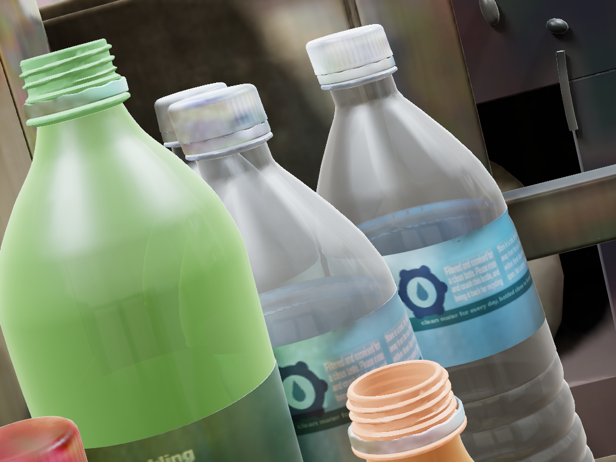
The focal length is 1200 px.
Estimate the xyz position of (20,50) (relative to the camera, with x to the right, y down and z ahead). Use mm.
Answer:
(-108, -68, 450)

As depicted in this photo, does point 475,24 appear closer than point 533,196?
No

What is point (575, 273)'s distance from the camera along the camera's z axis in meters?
1.533

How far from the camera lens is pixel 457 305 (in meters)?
0.427

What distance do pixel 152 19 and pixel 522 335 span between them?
0.197m

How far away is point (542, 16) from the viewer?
1101 millimetres

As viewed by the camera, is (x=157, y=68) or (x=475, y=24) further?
(x=475, y=24)

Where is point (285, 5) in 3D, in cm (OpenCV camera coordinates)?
(-0.9, -9.2, 48.9)

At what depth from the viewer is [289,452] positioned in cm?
33.4

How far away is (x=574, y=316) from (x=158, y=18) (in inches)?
38.39

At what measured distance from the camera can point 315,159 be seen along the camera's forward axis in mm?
502

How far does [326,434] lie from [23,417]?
0.092m

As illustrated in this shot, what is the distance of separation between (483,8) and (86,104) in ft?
2.715

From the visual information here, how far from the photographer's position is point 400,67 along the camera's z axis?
19.48 inches

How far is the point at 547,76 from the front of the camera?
1.113 meters

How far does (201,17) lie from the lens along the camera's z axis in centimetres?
49.1

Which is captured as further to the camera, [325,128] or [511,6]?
[511,6]

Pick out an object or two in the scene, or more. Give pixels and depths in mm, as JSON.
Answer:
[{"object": "orange bottle", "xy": [416, 412], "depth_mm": 302}]
